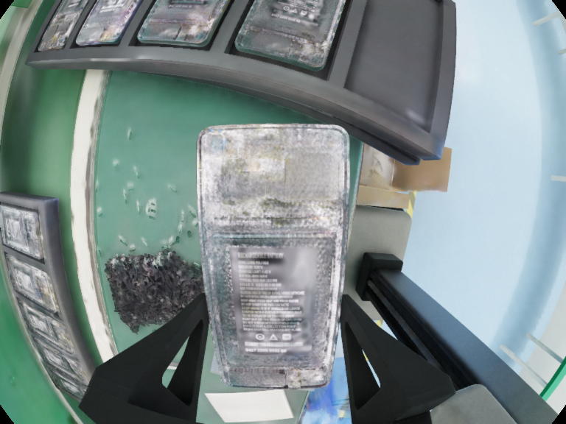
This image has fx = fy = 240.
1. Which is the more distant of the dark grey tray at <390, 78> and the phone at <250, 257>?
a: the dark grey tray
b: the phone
a
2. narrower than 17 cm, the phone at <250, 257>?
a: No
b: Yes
b
